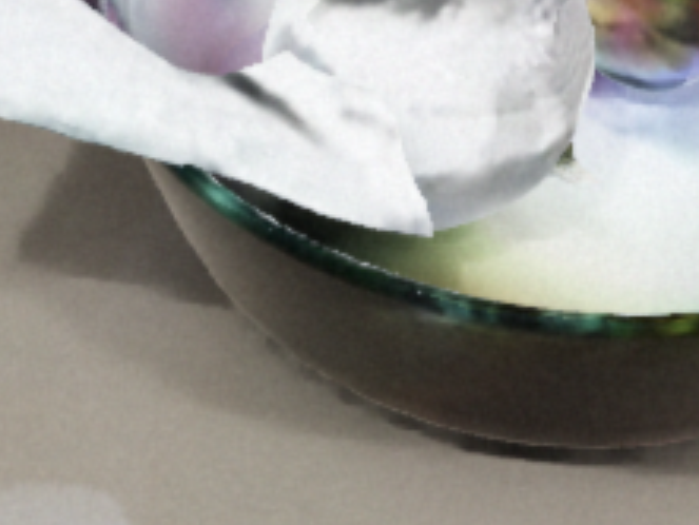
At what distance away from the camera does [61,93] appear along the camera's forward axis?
1.458 ft

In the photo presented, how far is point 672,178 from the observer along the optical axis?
514 millimetres

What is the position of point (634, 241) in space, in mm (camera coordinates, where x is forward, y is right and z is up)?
(501, 51, 4)

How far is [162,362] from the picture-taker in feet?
1.583

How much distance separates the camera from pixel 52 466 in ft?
1.522

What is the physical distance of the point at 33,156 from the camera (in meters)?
0.520

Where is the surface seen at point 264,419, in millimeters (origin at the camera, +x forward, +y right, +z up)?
(474, -15, -27)

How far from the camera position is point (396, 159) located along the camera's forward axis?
455 millimetres

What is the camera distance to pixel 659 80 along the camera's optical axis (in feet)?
1.703

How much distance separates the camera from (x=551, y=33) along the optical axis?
472mm

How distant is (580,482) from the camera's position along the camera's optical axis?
0.467 metres
